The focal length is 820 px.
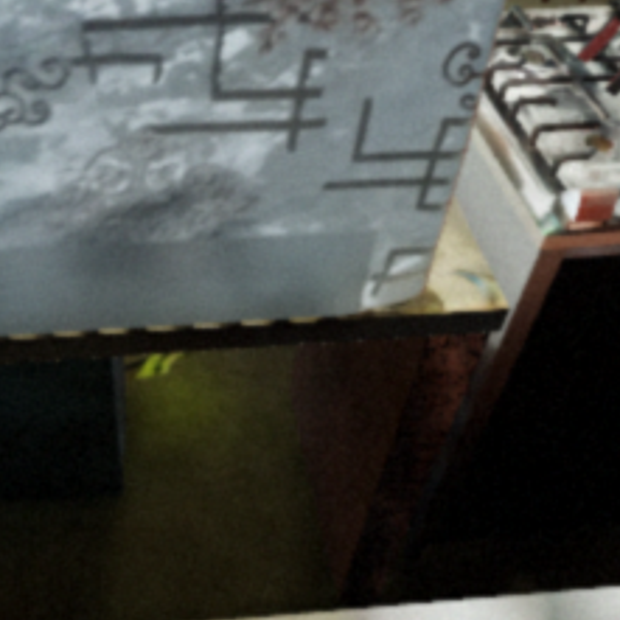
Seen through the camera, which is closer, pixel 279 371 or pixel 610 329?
pixel 610 329

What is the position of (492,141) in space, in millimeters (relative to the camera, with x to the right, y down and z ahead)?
(255, -239, 1280)

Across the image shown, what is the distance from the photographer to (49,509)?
1.767 meters

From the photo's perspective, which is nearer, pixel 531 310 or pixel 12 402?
pixel 531 310

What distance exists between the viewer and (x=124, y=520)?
1.774 m

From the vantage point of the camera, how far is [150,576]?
5.529 feet

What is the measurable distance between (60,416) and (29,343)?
610mm

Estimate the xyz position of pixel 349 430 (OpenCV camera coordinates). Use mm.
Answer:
(69, 231, 1565)

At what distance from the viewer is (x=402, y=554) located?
71.49 inches

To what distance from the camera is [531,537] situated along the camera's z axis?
1.895 meters

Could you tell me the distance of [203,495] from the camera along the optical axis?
1852mm

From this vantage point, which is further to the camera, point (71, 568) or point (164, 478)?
point (164, 478)

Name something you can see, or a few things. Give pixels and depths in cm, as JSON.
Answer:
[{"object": "black stove grate", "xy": [551, 178], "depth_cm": 121.7}]

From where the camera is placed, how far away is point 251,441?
6.502 ft

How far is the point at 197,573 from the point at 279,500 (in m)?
0.267

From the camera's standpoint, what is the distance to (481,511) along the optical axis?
1.656m

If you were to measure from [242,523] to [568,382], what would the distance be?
2.572ft

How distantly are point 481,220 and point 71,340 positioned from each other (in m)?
0.661
